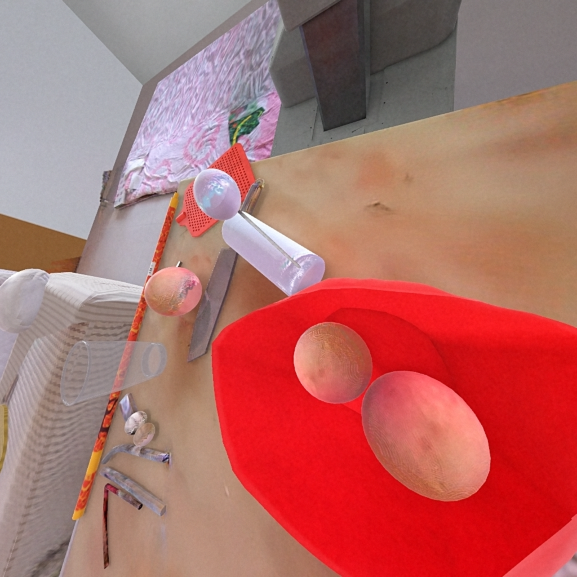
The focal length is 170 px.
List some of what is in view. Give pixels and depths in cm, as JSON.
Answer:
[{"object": "kitchen knife", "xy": [222, 285], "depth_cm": 26.3}, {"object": "pink peach", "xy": [171, 292], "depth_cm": 23.2}, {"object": "white cylinder", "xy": [273, 251], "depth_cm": 18.0}, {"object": "clear cup", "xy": [89, 375], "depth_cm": 20.4}]

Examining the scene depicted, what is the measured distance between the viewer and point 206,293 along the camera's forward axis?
27.4 centimetres

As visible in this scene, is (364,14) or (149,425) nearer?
(149,425)

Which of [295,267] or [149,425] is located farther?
[149,425]

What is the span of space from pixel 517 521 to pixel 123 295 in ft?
2.999

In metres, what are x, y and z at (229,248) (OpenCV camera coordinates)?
(-0.092, -0.062, 0.271)

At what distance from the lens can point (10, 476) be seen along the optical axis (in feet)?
1.753

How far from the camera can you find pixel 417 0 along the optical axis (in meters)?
0.382

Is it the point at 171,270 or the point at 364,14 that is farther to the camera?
the point at 364,14

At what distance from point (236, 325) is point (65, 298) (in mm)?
953

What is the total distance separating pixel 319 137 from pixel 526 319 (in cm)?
67.2

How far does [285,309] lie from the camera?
158 mm

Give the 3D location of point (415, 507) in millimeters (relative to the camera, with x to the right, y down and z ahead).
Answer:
(83, 144, 114)

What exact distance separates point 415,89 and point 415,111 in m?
0.066

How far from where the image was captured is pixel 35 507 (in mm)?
515

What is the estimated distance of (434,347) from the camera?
0.489 ft

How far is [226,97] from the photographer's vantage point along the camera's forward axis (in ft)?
4.040

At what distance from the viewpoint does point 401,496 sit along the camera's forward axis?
11.8 cm
